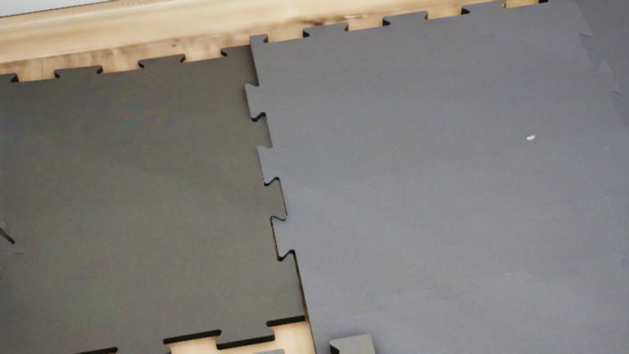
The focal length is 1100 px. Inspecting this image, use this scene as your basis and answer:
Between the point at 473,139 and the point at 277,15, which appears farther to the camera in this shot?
the point at 277,15

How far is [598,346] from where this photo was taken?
1222 millimetres

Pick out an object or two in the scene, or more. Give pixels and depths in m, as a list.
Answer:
- rubber floor tile (523, 124): 1.451 m

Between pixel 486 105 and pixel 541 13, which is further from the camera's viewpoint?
pixel 541 13

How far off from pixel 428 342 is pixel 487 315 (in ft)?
0.257

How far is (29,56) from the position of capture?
5.173 ft

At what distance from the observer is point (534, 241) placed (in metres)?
1.322

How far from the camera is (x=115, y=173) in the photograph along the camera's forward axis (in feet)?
4.655

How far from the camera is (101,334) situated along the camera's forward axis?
1.262 metres

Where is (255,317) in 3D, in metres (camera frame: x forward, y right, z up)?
(1.269, -0.069, -0.162)

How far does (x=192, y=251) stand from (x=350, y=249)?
0.632ft

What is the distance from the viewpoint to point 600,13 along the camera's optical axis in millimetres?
1592

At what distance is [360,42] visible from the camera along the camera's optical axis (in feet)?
5.145

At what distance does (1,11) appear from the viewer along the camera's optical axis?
1524 mm

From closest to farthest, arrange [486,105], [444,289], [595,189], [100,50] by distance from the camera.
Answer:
1. [444,289]
2. [595,189]
3. [486,105]
4. [100,50]

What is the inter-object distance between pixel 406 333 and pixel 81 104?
57.2 centimetres

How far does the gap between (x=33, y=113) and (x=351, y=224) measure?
475 millimetres

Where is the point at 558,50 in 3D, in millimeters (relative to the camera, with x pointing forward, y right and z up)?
(1542, 342, 177)
